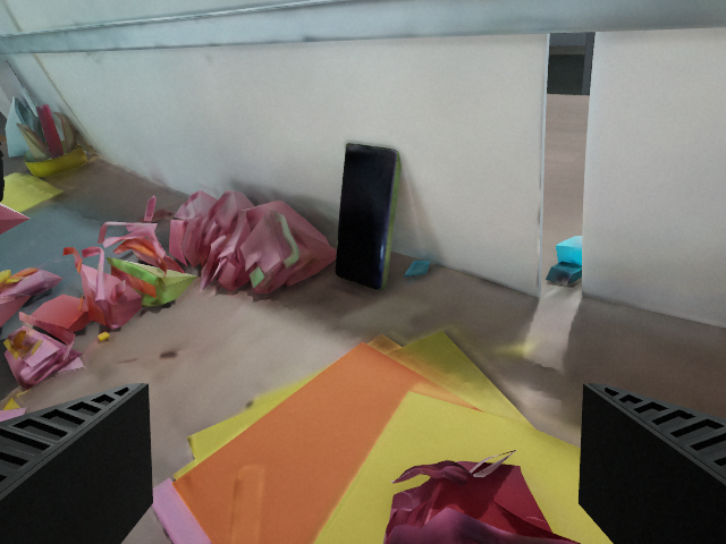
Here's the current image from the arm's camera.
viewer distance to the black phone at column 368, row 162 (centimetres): 54.4
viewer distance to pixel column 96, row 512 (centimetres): 8.5
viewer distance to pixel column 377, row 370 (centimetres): 46.2
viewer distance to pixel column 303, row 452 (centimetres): 39.9
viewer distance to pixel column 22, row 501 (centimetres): 6.6
